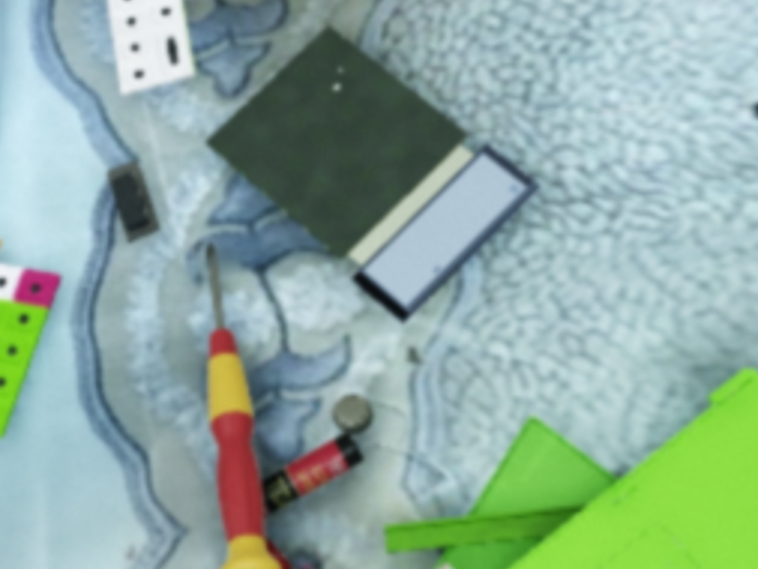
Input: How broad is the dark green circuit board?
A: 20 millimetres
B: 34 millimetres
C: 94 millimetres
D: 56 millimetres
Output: D
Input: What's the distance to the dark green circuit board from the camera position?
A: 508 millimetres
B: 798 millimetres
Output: A
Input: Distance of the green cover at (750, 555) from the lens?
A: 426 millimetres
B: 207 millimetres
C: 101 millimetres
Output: A
